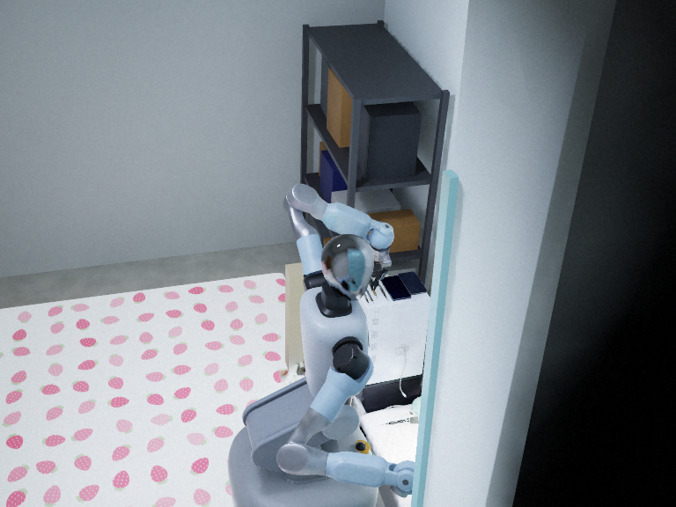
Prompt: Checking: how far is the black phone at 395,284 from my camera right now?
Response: About 10.7 feet from the camera.

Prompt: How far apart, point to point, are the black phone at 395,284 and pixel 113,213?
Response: Roughly 6.3 feet.

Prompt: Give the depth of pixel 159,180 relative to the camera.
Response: It's roughly 14.3 feet from the lens.

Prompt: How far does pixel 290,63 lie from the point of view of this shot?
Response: About 13.7 feet.

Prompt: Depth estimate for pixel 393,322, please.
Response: Maybe 10.6 feet.

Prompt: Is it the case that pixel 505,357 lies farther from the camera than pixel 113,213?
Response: no

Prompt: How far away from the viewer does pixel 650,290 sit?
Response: 4.8 feet or so.

